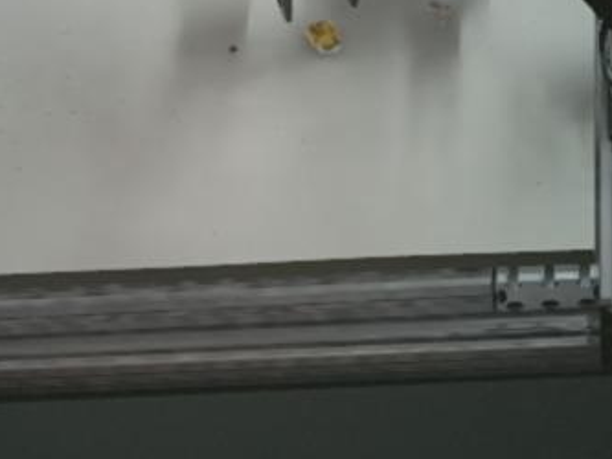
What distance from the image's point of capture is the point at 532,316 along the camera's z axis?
4.238 metres

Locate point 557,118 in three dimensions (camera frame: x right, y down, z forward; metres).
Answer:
(0.219, -0.097, 4.374)

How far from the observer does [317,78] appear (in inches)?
175.62

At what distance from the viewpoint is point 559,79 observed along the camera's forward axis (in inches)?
174.09

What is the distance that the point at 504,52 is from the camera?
4465mm

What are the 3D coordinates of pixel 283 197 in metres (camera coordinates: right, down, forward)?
(-0.019, -0.028, 4.316)

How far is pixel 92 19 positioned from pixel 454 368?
57.3cm

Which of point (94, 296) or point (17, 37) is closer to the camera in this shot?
point (94, 296)

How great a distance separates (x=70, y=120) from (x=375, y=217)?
32.6 cm

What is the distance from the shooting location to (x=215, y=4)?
180.07 inches

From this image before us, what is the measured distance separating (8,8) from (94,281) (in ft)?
1.412

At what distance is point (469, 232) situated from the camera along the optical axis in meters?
4.249

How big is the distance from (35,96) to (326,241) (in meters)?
0.364

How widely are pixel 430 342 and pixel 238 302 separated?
0.166m

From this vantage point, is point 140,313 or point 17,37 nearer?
point 140,313

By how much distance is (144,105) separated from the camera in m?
4.451

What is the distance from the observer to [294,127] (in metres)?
4.401

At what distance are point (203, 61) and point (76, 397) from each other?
40.0cm

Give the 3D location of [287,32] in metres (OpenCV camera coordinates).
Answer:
(-0.017, -0.178, 4.525)

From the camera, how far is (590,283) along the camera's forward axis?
421.5cm
